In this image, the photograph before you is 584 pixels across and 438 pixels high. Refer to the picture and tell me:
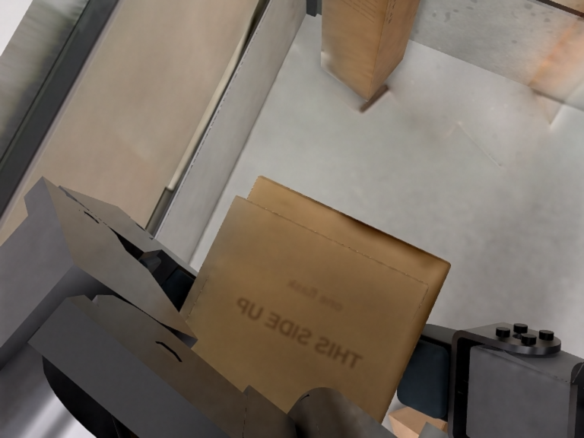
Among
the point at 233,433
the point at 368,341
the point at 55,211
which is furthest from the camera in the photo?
the point at 368,341

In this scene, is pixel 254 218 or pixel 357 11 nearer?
pixel 254 218

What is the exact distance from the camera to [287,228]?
0.177 m

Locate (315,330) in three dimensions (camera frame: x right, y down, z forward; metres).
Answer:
(0.007, 0.032, 0.172)

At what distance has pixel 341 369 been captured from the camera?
6.66 inches

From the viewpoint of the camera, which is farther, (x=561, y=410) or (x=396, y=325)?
(x=396, y=325)

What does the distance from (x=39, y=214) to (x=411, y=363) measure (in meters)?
0.124

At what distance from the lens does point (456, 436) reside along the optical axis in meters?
0.178

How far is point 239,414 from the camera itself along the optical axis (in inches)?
2.71

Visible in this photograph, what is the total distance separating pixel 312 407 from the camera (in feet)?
0.279

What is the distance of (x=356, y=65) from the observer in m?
0.574

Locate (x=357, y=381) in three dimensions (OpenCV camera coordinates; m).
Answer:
(0.018, 0.045, 0.168)

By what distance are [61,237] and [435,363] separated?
126 mm

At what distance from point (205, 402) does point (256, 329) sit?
11.1 centimetres

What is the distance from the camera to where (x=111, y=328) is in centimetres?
6.1

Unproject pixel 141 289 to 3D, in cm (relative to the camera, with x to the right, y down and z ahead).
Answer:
(-2.3, 1.1, 9.2)

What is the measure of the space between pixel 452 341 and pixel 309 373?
0.043 m

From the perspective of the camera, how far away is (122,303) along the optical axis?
7.5cm

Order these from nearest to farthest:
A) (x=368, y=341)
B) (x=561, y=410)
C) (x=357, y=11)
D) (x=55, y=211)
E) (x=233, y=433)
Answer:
(x=233, y=433), (x=55, y=211), (x=561, y=410), (x=368, y=341), (x=357, y=11)

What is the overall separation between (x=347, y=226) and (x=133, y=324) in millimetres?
113

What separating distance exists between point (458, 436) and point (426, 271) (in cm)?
5.1

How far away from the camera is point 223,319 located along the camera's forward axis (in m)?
0.175

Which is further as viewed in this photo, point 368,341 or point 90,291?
point 368,341
